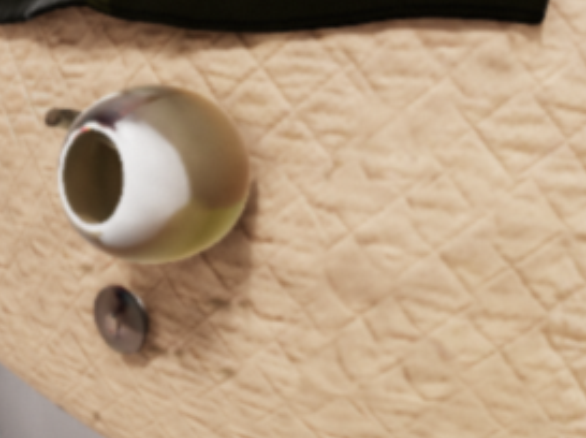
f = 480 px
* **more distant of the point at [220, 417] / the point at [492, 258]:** The point at [220, 417]
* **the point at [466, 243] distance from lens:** 8.1 in
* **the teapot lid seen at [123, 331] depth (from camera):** 11.1 in
